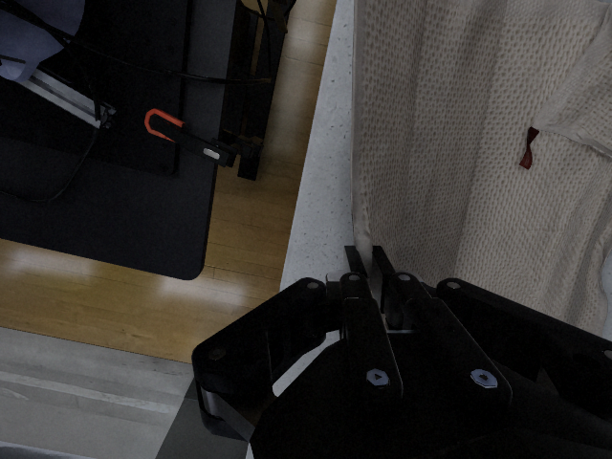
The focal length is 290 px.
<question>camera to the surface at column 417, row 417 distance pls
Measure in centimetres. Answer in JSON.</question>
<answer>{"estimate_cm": 6.7}</answer>
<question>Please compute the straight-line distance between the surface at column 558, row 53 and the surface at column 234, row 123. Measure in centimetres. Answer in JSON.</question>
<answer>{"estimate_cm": 95.8}</answer>
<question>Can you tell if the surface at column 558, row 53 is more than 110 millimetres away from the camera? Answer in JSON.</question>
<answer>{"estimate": true}</answer>
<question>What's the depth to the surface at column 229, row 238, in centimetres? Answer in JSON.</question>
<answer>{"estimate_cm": 124.4}</answer>
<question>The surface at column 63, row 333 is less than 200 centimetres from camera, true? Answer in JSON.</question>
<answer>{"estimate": true}</answer>
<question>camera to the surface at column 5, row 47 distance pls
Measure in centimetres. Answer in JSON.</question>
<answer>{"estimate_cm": 25.3}</answer>
